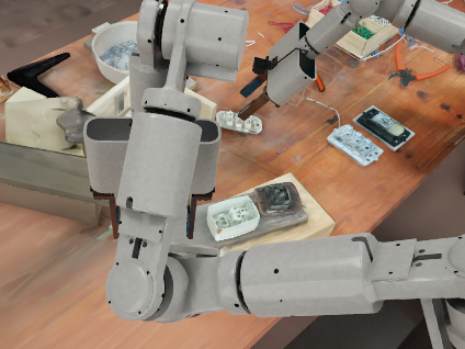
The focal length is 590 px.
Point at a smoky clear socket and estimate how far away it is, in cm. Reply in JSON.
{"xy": [288, 194], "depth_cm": 108.5}
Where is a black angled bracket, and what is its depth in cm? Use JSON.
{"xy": [32, 71], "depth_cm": 132.3}
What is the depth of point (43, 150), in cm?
109.3
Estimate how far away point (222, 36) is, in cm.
56.7
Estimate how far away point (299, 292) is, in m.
0.532
